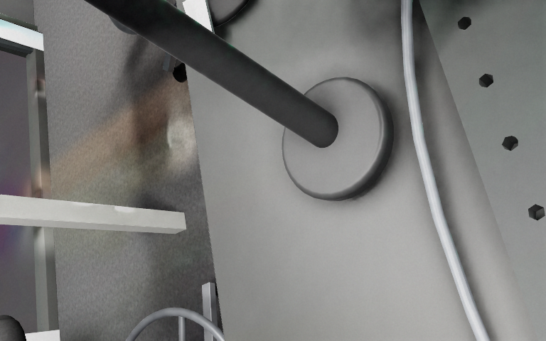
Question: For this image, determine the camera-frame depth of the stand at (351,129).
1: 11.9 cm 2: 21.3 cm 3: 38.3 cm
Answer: 2: 21.3 cm

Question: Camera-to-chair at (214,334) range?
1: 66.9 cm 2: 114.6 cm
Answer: 2: 114.6 cm

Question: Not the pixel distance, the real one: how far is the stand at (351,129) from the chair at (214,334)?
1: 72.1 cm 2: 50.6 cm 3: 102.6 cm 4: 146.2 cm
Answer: 3: 102.6 cm

